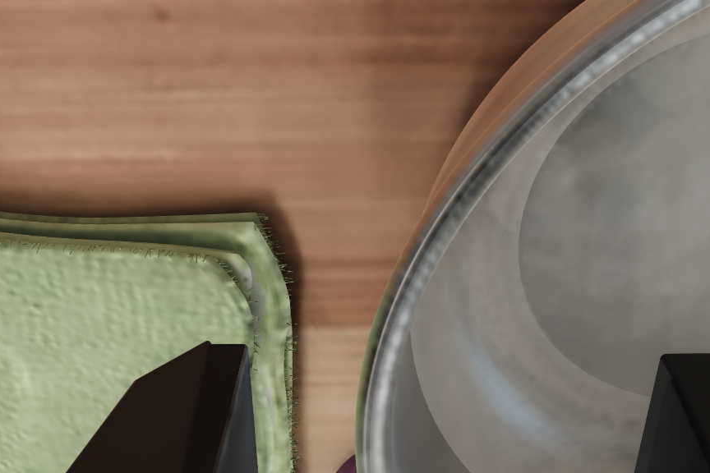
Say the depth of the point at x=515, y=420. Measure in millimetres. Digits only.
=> 141
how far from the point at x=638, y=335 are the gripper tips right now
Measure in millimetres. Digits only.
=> 63
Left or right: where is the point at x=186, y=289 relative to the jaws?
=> left
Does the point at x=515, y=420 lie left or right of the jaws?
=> right
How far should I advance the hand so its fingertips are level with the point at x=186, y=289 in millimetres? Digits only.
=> 36
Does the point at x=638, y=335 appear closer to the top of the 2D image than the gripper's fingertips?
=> yes
